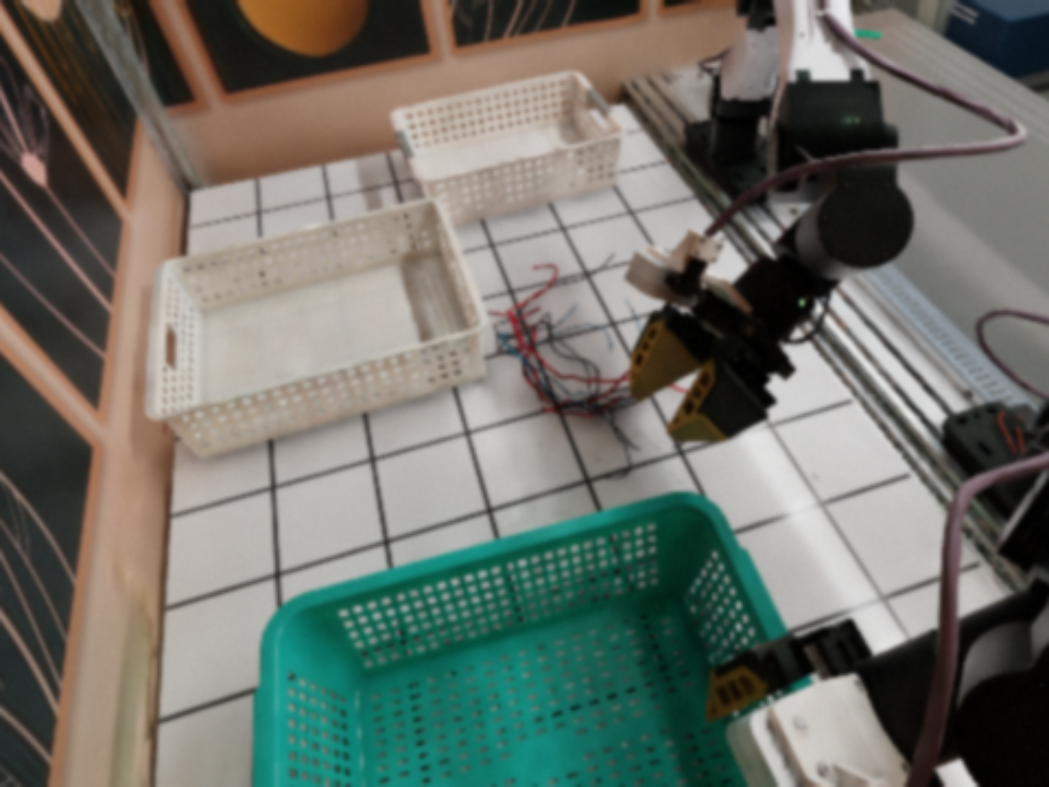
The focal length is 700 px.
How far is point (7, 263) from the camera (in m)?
0.56
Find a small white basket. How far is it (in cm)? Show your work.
Location: (481, 182)
Endpoints: (412, 170), (620, 119)
Apparent span = sqrt((620 - 412)^2 + (170 - 119)^2) = 214 px
Actual span: about 29.7 cm
Distance from the camera = focal length * actual span / apparent span = 700 * 29.7 / 214 = 97.1 cm
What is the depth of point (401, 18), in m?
1.04
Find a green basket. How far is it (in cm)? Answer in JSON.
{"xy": [311, 654], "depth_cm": 52.3}
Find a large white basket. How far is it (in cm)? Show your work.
Location: (420, 346)
Endpoints: (146, 370), (472, 277)
Apparent span = sqrt((472 - 146)^2 + (370 - 277)^2) = 339 px
Actual span: about 34.2 cm
Distance from the camera = focal length * actual span / apparent span = 700 * 34.2 / 339 = 70.6 cm
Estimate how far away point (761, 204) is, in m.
0.98
